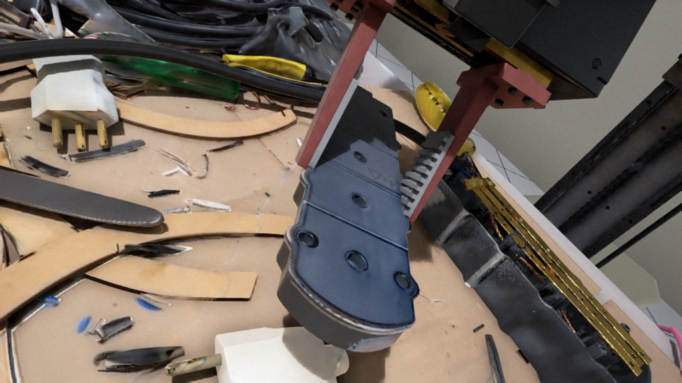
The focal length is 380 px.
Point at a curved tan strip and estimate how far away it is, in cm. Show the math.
Position in the image: (167, 284)
Opposite edges: (167, 299), (172, 264)
Apparent size = √((172 - 167)² + (299 - 264)²) = 35 px
True size ≈ 1.6 cm
Depth = focal length · true size / apparent size = 380 · 1.6 / 35 = 17.4 cm
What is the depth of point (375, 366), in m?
0.180
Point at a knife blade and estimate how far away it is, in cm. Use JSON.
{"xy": [92, 206], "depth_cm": 16.4}
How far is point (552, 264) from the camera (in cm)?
23.0
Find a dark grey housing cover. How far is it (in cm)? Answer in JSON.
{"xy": [353, 225], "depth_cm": 14.5}
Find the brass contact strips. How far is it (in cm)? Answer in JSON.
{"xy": [606, 335], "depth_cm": 20.0}
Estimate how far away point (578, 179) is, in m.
0.741
